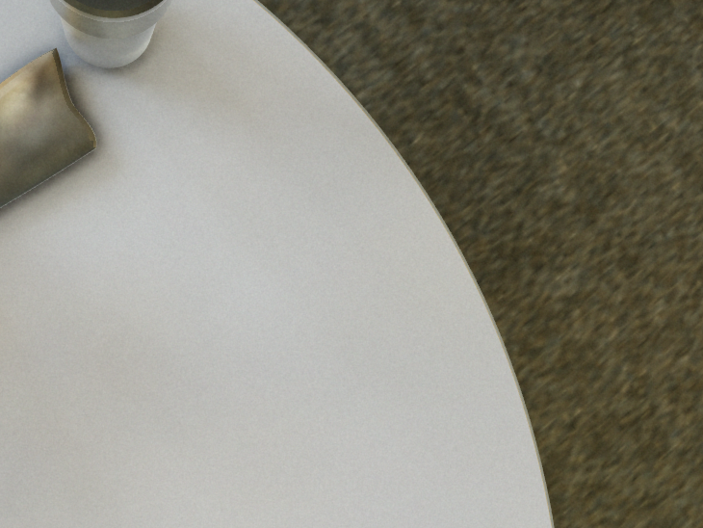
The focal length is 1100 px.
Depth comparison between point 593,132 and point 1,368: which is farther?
point 593,132
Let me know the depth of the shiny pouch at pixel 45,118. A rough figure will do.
80cm
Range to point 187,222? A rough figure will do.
85cm
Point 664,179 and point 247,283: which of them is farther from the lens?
point 664,179
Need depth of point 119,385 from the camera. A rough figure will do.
83cm
